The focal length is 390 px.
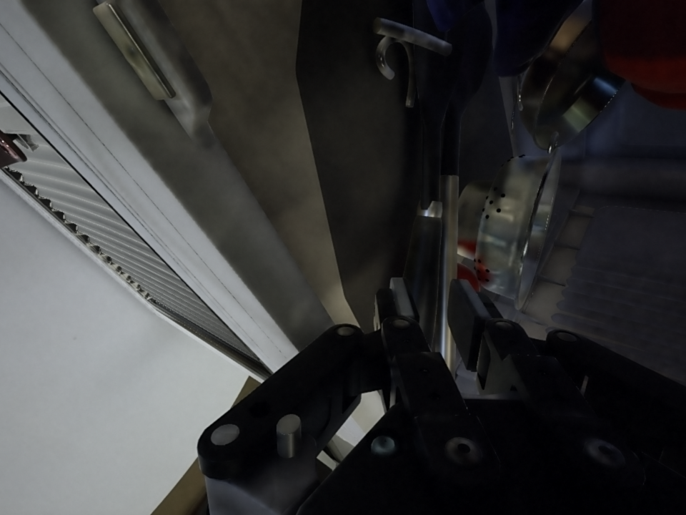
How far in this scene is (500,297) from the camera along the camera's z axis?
27.6cm

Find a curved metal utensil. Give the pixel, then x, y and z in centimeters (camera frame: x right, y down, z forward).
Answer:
[389, 28], at (1.8, -8.9, 15.0)

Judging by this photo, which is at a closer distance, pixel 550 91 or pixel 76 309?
pixel 550 91

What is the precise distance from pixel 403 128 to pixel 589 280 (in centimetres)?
17.2

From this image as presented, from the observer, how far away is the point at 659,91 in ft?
0.390

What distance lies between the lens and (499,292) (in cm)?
23.7

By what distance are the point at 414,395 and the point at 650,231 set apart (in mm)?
279

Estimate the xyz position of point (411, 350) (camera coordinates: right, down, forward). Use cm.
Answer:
(2.0, 2.7, 11.0)

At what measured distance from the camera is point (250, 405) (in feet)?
0.292

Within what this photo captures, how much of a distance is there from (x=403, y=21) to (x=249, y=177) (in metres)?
0.117

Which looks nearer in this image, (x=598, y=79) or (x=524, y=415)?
(x=524, y=415)

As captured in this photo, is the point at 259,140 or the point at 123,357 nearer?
the point at 259,140

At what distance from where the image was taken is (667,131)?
26.6cm

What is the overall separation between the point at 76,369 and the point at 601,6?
17.81 inches

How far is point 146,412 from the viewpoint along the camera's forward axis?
433 millimetres

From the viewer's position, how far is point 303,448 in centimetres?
8.6

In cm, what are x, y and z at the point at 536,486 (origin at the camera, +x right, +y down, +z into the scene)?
(3.7, 4.3, 7.2)

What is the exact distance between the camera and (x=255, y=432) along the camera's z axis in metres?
0.082

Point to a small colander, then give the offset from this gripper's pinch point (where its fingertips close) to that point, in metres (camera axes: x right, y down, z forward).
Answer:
(514, 219), offset (0.056, -0.040, 0.036)
